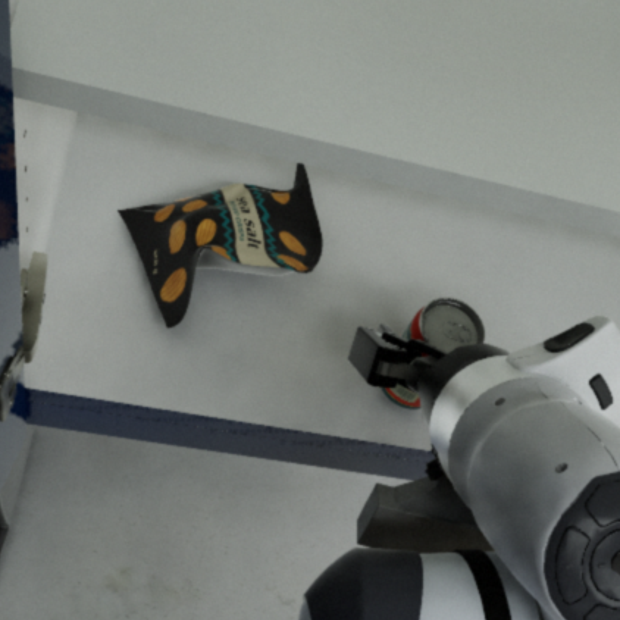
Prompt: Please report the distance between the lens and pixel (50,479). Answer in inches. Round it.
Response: Pixel (50,479) sits about 50 inches away.

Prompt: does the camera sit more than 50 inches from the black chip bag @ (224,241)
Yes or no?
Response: no

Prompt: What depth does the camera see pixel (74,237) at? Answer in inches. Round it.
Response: Maybe 29 inches.

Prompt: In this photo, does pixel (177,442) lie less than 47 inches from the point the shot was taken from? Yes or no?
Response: yes

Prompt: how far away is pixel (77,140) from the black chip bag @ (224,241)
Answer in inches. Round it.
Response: About 7 inches apart.

